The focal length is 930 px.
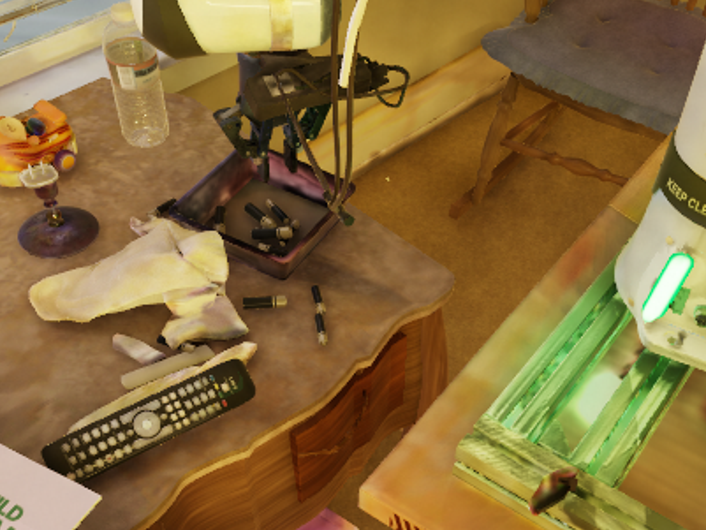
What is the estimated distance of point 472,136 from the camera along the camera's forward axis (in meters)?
2.350

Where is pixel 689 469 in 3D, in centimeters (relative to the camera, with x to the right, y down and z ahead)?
(26.8, 16.2, 70.1)

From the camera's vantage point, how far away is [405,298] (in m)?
1.133

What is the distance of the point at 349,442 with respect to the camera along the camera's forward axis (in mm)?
1156

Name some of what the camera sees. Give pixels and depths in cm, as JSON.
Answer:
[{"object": "water bottle", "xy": [145, 122], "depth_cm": 130.2}, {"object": "cloth", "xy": [189, 279], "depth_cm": 105.2}]

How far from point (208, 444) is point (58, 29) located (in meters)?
0.843

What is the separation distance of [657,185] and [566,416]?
0.199 meters

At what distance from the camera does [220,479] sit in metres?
1.015

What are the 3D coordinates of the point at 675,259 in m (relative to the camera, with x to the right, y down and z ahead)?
(0.242, -0.004, 0.673)

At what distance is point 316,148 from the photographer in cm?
206.3

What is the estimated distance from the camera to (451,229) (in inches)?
82.43

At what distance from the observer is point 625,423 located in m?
0.699

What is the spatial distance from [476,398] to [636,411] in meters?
0.131

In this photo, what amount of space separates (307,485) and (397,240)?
33.2 cm

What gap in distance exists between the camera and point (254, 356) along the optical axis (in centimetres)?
106.5
